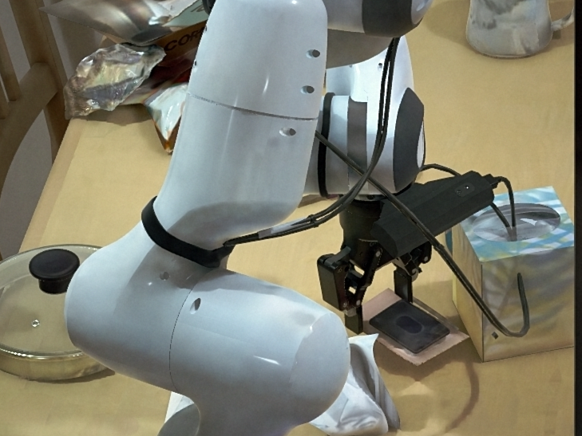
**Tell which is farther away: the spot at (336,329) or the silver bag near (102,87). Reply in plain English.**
Out of the spot at (336,329) and the silver bag near (102,87), the one further from the camera is the silver bag near (102,87).

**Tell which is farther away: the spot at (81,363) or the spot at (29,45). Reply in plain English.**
Out of the spot at (81,363) and the spot at (29,45), the one further from the camera is the spot at (29,45).

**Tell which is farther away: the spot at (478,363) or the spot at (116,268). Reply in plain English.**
Out of the spot at (478,363) and the spot at (116,268), the one further from the camera is the spot at (478,363).

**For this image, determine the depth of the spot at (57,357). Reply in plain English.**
The camera sees the spot at (57,357) at a depth of 2.88 metres.

